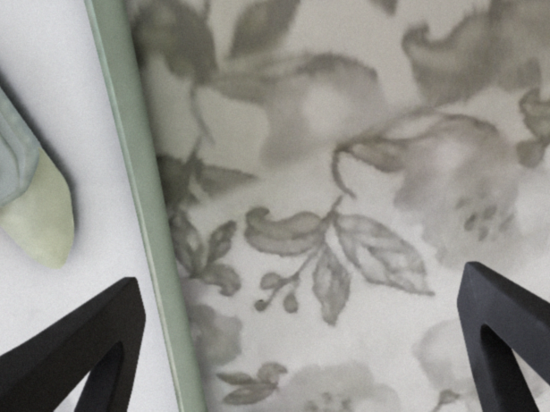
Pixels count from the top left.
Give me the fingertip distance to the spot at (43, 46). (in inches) Roughly 5.6 inches
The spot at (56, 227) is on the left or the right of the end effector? Left
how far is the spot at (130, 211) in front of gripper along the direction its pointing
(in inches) Roughly 3.2 inches
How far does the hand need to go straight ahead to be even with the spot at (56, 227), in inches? Roughly 2.7 inches
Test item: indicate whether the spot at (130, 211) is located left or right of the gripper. Left
